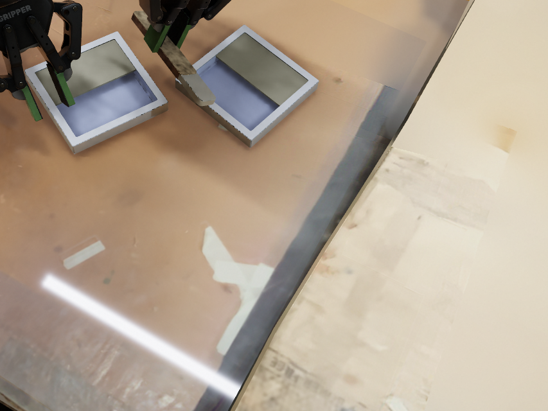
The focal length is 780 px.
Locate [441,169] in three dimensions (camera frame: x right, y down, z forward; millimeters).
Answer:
(189, -40, 884)

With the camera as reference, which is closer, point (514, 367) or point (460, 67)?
point (514, 367)

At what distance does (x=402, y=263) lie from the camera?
82.1 centimetres

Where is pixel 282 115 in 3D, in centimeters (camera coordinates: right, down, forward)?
(1.0, -10.4, 90.6)

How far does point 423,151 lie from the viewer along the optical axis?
89.3 cm

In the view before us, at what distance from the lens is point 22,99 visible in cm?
81.4

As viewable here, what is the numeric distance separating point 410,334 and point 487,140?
10.38 inches

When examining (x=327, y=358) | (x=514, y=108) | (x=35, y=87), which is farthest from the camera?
(x=514, y=108)

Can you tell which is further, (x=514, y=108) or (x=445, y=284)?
(x=514, y=108)

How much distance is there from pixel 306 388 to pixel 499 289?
23.4cm

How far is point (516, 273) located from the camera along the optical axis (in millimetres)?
831

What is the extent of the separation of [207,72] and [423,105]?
10.21 inches

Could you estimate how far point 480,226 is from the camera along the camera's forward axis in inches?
33.61

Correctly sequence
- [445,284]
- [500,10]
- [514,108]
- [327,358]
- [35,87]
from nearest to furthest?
[327,358] < [445,284] < [35,87] < [514,108] < [500,10]

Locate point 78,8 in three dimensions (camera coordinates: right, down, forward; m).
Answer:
(-0.204, -0.206, 0.808)

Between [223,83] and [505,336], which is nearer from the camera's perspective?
[505,336]

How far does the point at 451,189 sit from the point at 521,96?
17.0 cm

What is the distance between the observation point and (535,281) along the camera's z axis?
828 mm

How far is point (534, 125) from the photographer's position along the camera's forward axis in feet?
3.046

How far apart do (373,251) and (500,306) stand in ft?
0.460

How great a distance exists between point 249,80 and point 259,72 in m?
0.018

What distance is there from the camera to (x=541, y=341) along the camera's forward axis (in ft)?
2.612

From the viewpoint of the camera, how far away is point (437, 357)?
77.6 cm
